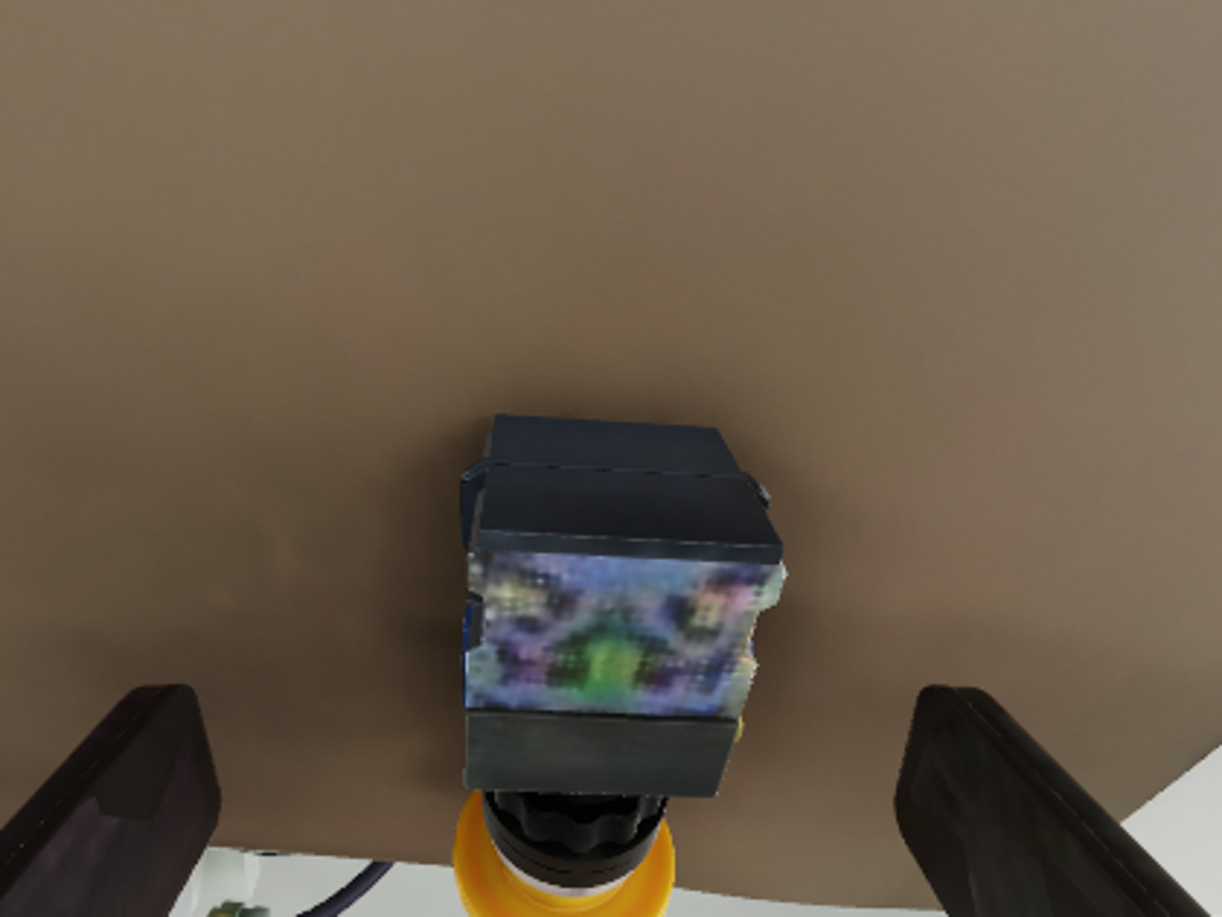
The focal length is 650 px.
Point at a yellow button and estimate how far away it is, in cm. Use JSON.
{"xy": [562, 863], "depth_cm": 8.9}
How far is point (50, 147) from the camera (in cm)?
6.9
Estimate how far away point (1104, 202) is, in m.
0.073
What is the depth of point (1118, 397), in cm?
8.6
